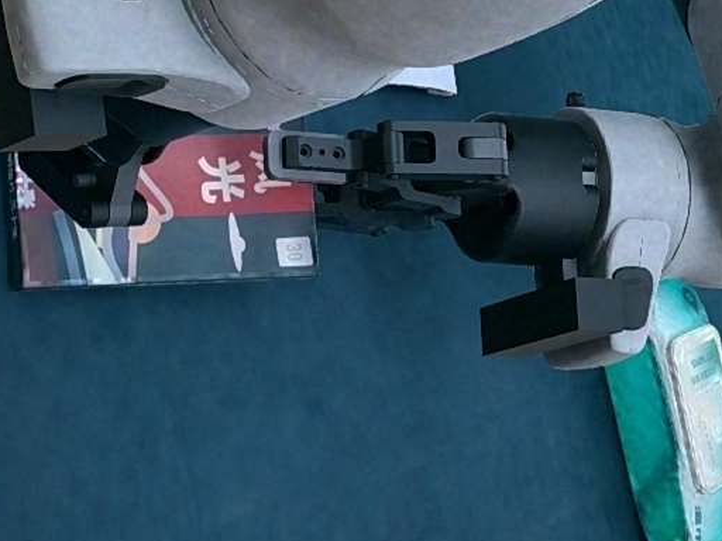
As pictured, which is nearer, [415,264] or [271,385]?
[271,385]

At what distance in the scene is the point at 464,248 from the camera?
0.810 meters

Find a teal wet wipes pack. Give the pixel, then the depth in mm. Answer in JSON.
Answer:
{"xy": [684, 452], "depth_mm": 1050}

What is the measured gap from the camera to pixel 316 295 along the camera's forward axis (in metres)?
0.859

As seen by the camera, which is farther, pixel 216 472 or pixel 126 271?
pixel 216 472

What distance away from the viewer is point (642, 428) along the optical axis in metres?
1.056

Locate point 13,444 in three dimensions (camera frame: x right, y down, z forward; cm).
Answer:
(-14.9, 7.5, 69.3)

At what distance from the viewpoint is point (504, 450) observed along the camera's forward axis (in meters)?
0.971

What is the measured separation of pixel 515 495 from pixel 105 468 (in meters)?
0.322

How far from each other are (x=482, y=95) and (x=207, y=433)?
1.078 feet

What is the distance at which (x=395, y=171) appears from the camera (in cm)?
71.8

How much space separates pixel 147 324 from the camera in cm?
76.2

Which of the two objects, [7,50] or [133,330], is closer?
[7,50]

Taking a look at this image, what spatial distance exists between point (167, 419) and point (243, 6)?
13.30 inches

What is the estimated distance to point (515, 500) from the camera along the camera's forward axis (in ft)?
3.189

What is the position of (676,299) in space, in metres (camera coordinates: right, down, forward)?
(0.209, 0.019, 1.079)

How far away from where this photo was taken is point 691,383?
1059 mm

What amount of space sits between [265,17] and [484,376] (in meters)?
0.530
